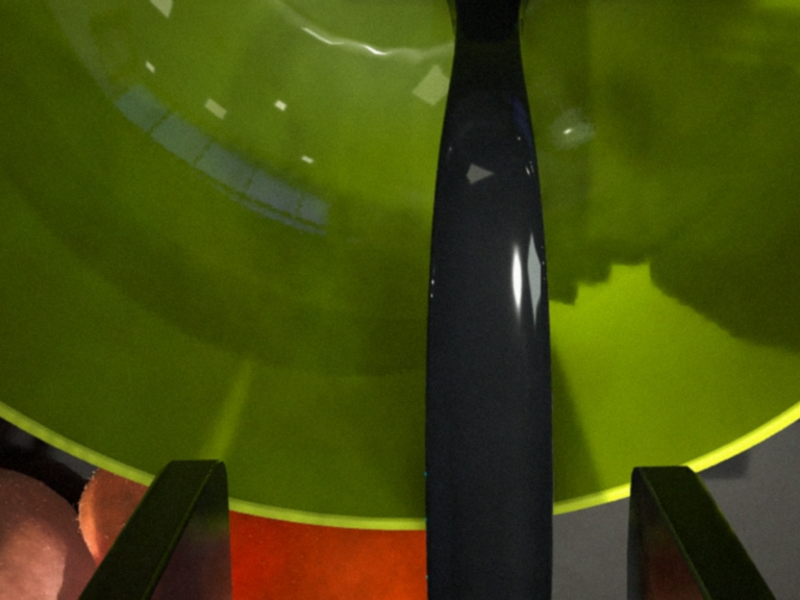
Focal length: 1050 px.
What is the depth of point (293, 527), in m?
0.234
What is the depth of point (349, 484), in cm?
18.6
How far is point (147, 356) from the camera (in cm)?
19.3
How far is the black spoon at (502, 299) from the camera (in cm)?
16.6
